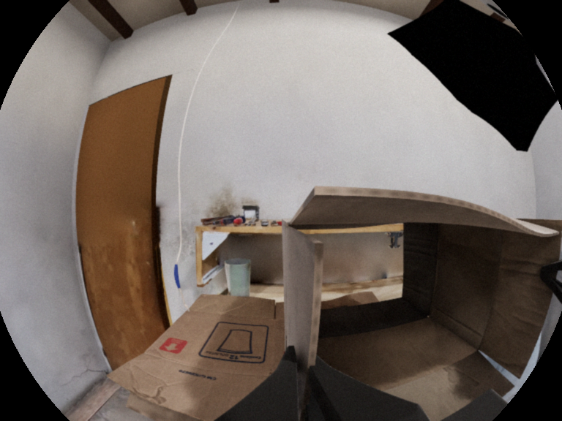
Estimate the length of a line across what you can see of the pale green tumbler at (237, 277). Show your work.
True size ≈ 7.9 cm
Edges: (226, 277), (250, 277)
Size in the image = 250 - 226 = 24 px
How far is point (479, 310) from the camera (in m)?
0.19
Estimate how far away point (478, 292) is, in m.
0.20
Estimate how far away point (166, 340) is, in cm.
33.4
